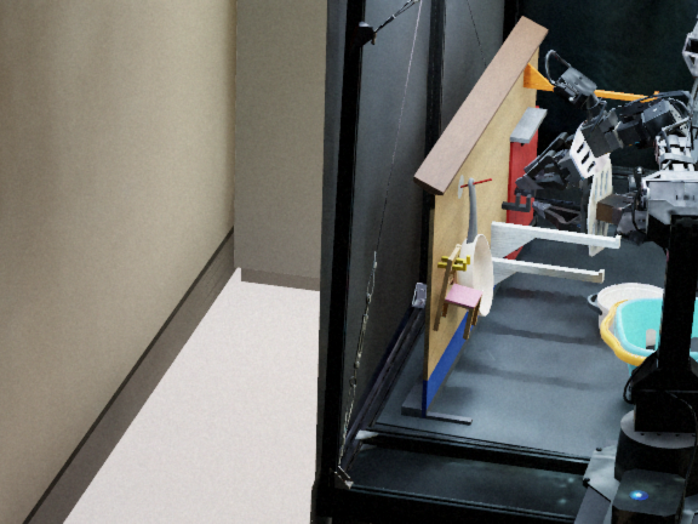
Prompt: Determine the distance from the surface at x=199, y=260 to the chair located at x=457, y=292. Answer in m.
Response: 2.08

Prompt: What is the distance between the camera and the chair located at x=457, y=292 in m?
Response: 4.07

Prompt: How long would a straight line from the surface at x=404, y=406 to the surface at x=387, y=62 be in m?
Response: 0.49

